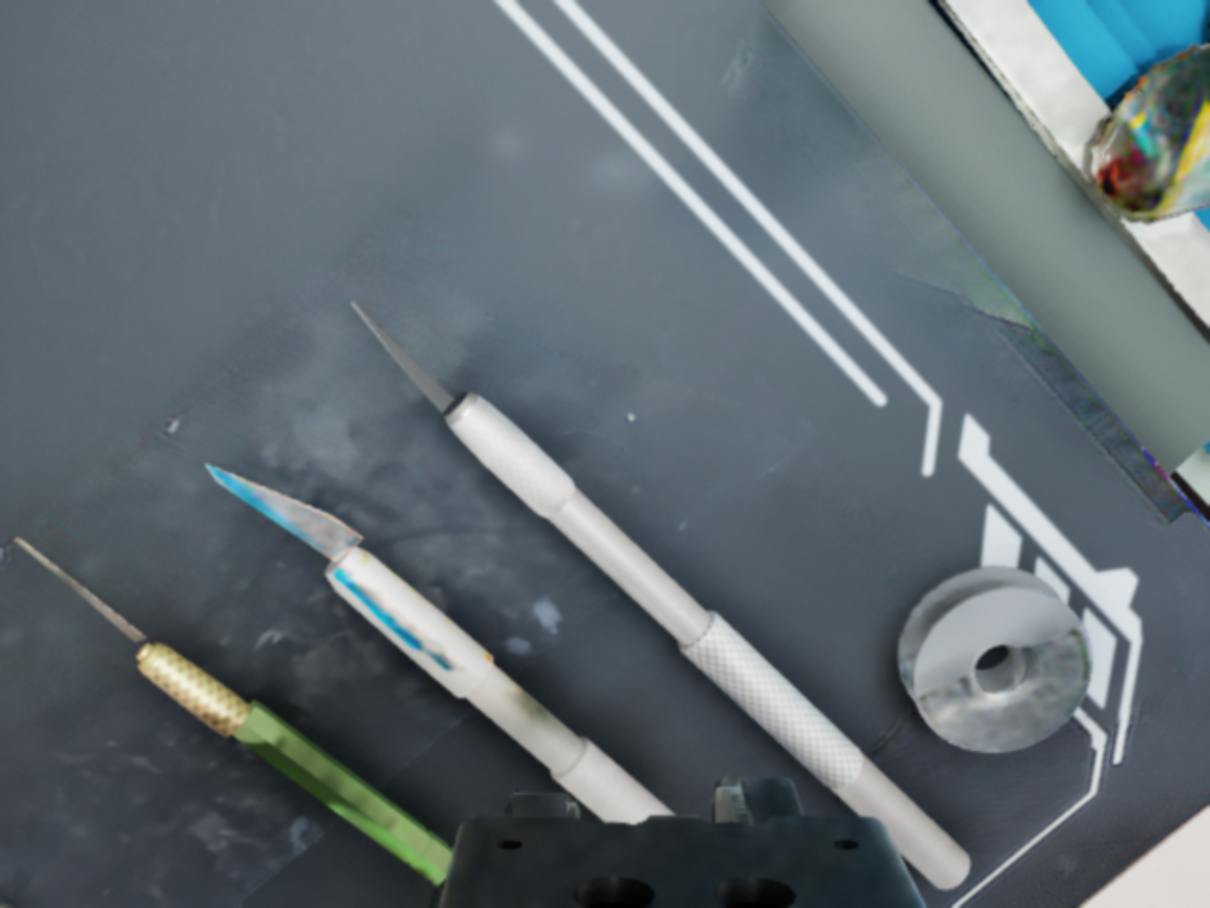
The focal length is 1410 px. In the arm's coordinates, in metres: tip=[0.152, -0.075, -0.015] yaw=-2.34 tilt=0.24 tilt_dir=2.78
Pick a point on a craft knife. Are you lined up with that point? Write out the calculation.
Craft knife: at (624, 803)
Where the gripper would land: (620, 682)
Offset right in the image ≈ 0.000 m
Offset up in the image ≈ -0.017 m
Image right, in the arm's axes = (cos(yaw), sin(yaw)) = (cos(-2.34), sin(-2.34)) = (-0.696, -0.718)
Image up, in the arm's axes = (-sin(yaw), cos(yaw)) = (0.718, -0.696)
Move = offset right · image right + offset up · image up = 0.000 · (-0.696, -0.718) + (-0.017) · (0.718, -0.696) = (-0.012, 0.012) m
New position = tip + move = (0.152, -0.075) + (-0.012, 0.012) = (0.140, -0.063) m
Length of the move = √((-0.012)² + 0.012²) = 0.017 m
Lined up (within 0.02 m)? 0.017 < 0.02, so yes
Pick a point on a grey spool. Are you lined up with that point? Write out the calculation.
Grey spool: at (1008, 611)
Where the gripper would land: (620, 682)
Offset right in the image ≈ 0.060 m
Offset up in the image ≈ 0.015 m
Image right, in the arm's axes = (cos(yaw), sin(yaw)) = (cos(-2.34), sin(-2.34)) = (-0.696, -0.718)
Image up, in the arm's axes = (-sin(yaw), cos(yaw)) = (0.718, -0.696)
Move = offset right · image right + offset up · image up = 0.060 · (-0.696, -0.718) + 0.015 · (0.718, -0.696) = (-0.031, -0.054) m
New position = tip + move = (0.152, -0.075) + (-0.031, -0.054) = (0.121, -0.129) m
Length of the move = √((-0.031)² + (-0.054)²) = 0.062 m
Lined up (within 0.02 m)? 0.062 ≥ 0.02, so no
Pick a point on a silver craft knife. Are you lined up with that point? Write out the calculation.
Silver craft knife: at (537, 481)
Where the gripper would land: (620, 682)
Offset right in the image ≈ -0.014 m
Offset up in the image ≈ 0.038 m
Image right, in the arm's axes = (cos(yaw), sin(yaw)) = (cos(-2.34), sin(-2.34)) = (-0.696, -0.718)
Image up, in the arm's axes = (-sin(yaw), cos(yaw)) = (0.718, -0.696)
Move = offset right · image right + offset up · image up = -0.014 · (-0.696, -0.718) + 0.038 · (0.718, -0.696) = (0.037, -0.016) m
New position = tip + move = (0.152, -0.075) + (0.037, -0.016) = (0.189, -0.091) m
Length of the move = √(0.037² + (-0.016)²) = 0.040 m
Lined up (within 0.02 m)? 0.040 ≥ 0.02, so no
